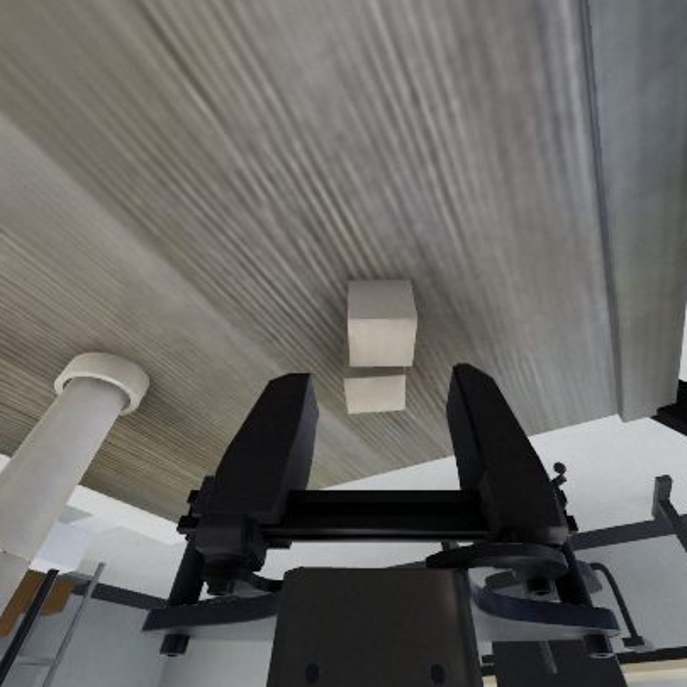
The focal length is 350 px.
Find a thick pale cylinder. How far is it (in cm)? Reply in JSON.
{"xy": [16, 523], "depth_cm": 13.7}
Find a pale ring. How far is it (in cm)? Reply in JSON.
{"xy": [136, 380], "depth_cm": 19.6}
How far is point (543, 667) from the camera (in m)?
1.321
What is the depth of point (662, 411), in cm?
23.2
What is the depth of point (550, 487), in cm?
8.6
